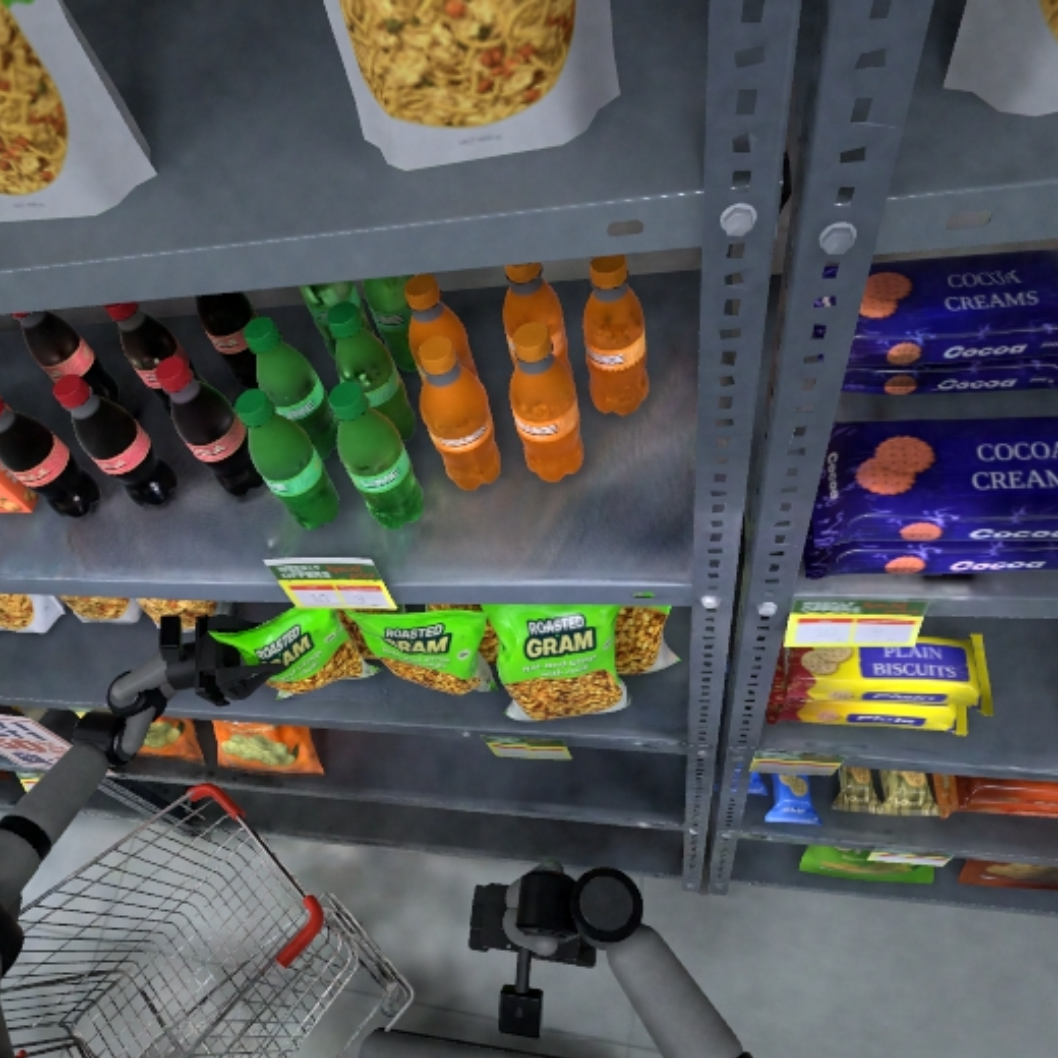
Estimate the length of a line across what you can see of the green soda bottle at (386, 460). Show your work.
Real size: about 5.3 cm
Endpoints: (352, 478), (406, 451)
Size in pixels = sqrt((406 - 352)^2 + (478 - 451)^2) = 60 px
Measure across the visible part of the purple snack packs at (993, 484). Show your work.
Real size: about 9.8 cm
Endpoints: (993, 417), (993, 540)
Size in pixels = 540 - 417 = 123 px
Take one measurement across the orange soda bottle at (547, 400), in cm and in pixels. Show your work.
Real size: about 5.3 cm
Endpoints: (512, 407), (575, 396)
Size in pixels = sqrt((575 - 512)^2 + (407 - 396)^2) = 64 px
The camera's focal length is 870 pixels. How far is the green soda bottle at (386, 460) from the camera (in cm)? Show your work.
Distance from the camera = focal length * real size / size in pixels = 870 * 5.3 / 60 = 76.8 cm
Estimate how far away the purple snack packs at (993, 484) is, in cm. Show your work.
Distance from the camera = focal length * real size / size in pixels = 870 * 9.8 / 123 = 69.3 cm
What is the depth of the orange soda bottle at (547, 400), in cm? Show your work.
Distance from the camera = focal length * real size / size in pixels = 870 * 5.3 / 64 = 72.0 cm
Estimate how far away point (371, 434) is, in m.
0.727
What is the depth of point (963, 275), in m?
0.735
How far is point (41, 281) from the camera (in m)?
0.530
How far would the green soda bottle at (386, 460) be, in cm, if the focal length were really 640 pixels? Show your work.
Distance from the camera = focal length * real size / size in pixels = 640 * 5.3 / 60 = 56.5 cm
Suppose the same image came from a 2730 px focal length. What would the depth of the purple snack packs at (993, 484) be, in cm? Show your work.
Distance from the camera = focal length * real size / size in pixels = 2730 * 9.8 / 123 = 217.5 cm
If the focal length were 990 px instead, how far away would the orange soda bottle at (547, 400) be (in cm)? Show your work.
Distance from the camera = focal length * real size / size in pixels = 990 * 5.3 / 64 = 82.0 cm
